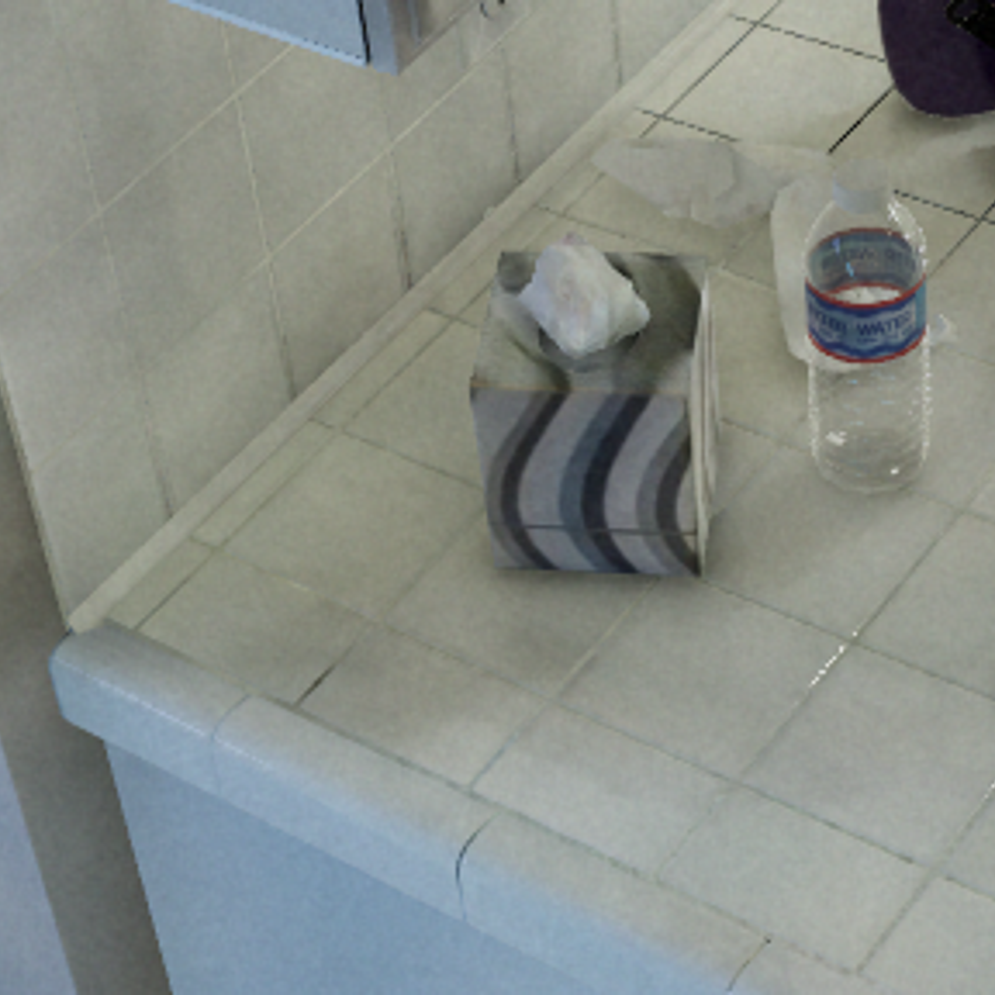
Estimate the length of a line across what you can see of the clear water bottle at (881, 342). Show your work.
Real size ≈ 6.3 cm
Edge pixels: (805, 342), (929, 342)
Size in the image = 929 − 805 = 124 px
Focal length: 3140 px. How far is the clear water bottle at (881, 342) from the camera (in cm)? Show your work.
Depth = focal length × real size / size in the image = 3140 × 6.3 / 124 = 159.5 cm
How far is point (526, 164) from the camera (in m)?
1.92
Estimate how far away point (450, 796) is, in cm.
158.2
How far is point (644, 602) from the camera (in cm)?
166.0
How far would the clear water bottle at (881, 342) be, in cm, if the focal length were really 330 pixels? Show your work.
Depth = focal length × real size / size in the image = 330 × 6.3 / 124 = 16.8 cm
